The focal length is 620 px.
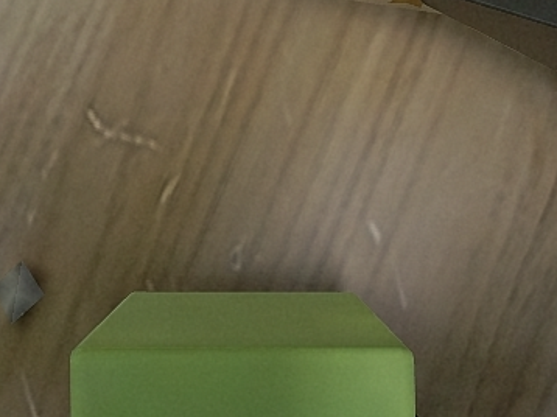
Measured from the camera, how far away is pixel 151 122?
156 millimetres

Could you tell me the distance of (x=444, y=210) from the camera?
16.2 cm

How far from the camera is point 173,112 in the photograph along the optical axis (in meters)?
0.156

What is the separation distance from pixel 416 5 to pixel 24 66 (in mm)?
100

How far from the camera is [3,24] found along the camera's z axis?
0.152m

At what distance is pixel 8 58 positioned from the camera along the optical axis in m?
0.152

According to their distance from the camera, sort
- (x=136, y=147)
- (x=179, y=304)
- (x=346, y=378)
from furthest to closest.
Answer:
1. (x=136, y=147)
2. (x=179, y=304)
3. (x=346, y=378)

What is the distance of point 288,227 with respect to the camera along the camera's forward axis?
0.160 m

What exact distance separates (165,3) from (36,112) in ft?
0.142

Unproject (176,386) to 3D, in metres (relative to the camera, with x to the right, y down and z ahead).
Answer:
(-0.016, 0.028, 0.098)

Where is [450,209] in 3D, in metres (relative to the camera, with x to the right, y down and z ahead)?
(0.043, 0.000, 0.162)

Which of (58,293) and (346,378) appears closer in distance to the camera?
(346,378)

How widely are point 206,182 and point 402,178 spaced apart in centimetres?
5.0

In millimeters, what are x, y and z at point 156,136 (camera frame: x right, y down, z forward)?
(-31, -18, 156)

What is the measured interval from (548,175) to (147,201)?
10.2 cm

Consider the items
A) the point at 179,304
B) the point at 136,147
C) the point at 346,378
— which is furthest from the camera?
the point at 136,147

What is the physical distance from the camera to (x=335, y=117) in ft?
0.522

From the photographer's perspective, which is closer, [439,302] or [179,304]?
[179,304]

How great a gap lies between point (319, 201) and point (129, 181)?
49 mm

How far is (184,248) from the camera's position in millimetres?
158

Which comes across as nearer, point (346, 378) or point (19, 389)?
point (346, 378)

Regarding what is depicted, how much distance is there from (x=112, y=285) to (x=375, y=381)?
8.1 centimetres

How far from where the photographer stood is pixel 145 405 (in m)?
0.098
